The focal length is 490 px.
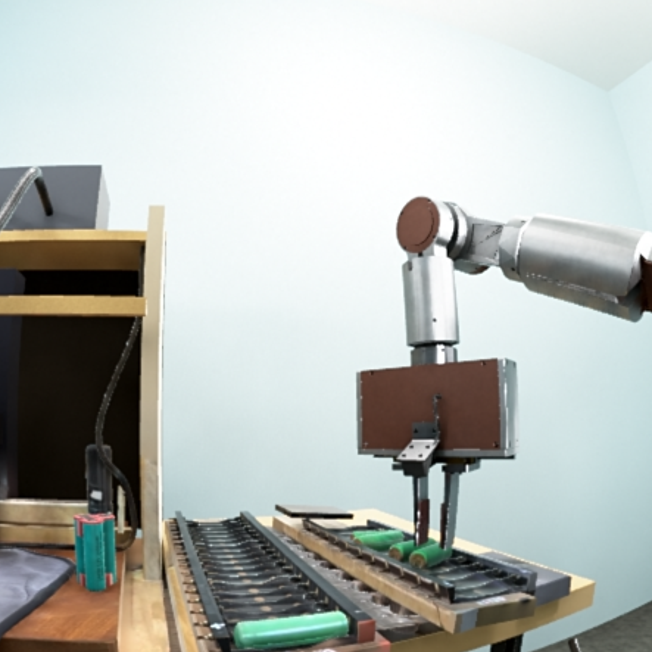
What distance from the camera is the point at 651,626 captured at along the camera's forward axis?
148.5 centimetres

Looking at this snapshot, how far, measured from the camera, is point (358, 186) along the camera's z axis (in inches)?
61.29

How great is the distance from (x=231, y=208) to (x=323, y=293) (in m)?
0.37

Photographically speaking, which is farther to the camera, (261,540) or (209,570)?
(261,540)

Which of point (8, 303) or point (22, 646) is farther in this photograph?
point (8, 303)

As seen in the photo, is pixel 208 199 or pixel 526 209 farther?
pixel 526 209

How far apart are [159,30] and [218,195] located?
0.72m

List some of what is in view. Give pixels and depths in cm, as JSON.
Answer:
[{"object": "black cell rack", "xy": [247, 554], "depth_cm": 45.8}]

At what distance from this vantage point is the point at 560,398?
1681mm

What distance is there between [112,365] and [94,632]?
22.33 inches

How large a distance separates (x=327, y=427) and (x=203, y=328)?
44.6cm

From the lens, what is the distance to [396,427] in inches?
17.57

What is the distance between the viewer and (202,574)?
0.34m

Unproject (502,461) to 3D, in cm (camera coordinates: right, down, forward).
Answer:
(61.1, 44.1, 154.9)

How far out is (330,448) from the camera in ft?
4.47

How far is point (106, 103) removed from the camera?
1343 mm

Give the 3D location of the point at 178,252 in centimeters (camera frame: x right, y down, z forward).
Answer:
(-41.1, -21.3, 132.8)

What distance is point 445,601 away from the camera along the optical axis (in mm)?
321
